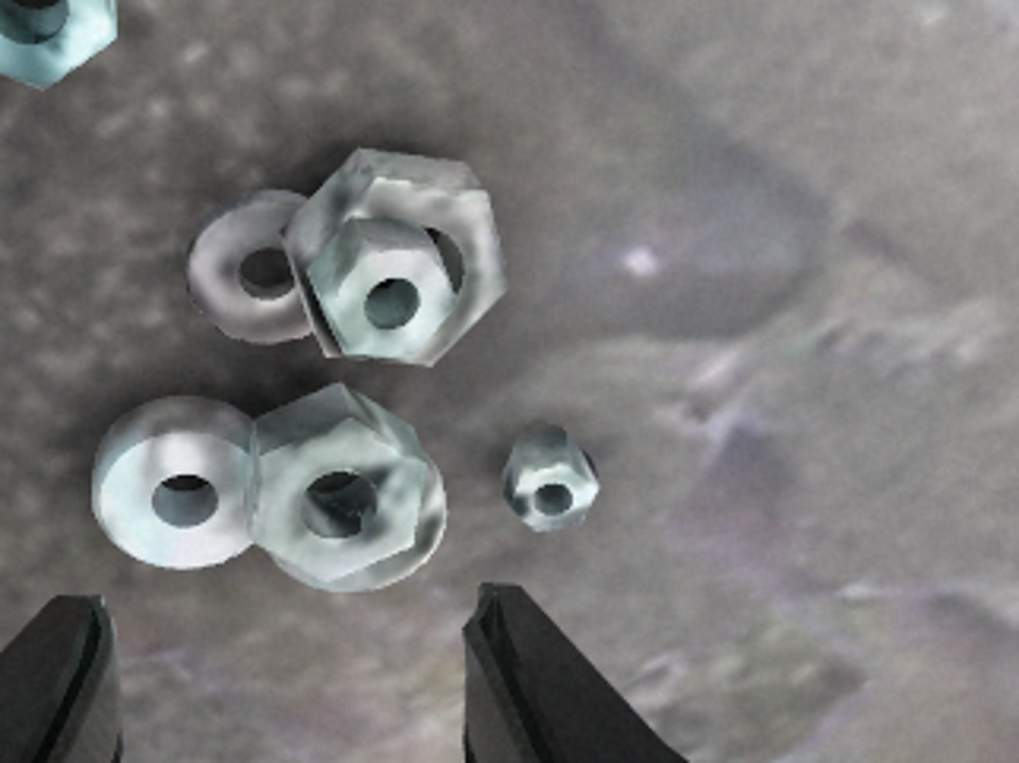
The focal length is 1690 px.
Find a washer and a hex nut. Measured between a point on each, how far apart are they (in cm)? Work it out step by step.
Washer: pixel (194, 419), depth ≈ 19.5 cm
Hex nut: pixel (299, 523), depth ≈ 19.1 cm
Offset across the image ≈ 1.7 cm
Depth offset = 19.5 − 19.1 = 0.4 cm
Distance = √(offset across the image² + depth offset²) = √(1.7² + 0.4²) = 1.7 cm
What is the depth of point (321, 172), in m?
0.188
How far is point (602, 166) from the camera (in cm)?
18.9
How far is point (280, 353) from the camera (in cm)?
19.9
